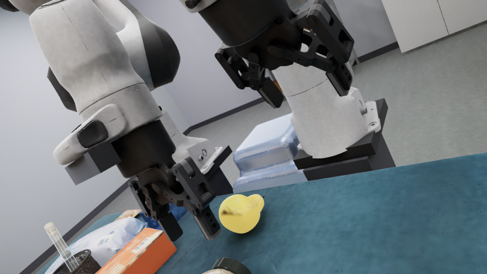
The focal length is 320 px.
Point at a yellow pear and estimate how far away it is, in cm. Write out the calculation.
Position in the image: (240, 221)
Edges: (218, 213), (260, 213)
Apparent size = 260 - 218 = 42 px
True size ≈ 7.5 cm
Depth = focal length · true size / apparent size = 320 · 7.5 / 42 = 57.1 cm
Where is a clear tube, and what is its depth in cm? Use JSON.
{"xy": [51, 231], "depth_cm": 68.5}
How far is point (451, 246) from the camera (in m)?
0.352
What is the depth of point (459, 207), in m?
0.392
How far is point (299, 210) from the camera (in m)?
0.559
